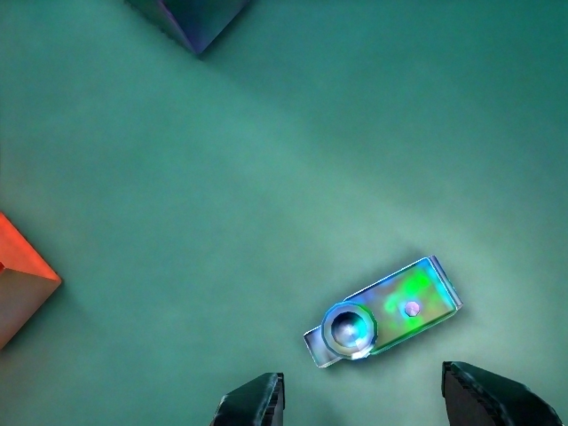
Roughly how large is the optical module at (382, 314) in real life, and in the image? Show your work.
Actual span ≈ 3.3 cm
Edges: (310, 352), (449, 280)
Span in pixels = sqrt((449 - 310)^2 + (352 - 280)^2) = 157 px
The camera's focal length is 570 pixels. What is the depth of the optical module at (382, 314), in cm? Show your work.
Depth = focal length * actual span / span in pixels = 570 * 3.3 / 157 = 12.0 cm
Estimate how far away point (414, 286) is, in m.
0.118
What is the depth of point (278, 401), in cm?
8.8
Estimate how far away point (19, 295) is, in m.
0.134
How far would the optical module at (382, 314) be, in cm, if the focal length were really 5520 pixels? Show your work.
Depth = focal length * actual span / span in pixels = 5520 * 3.3 / 157 = 116.0 cm
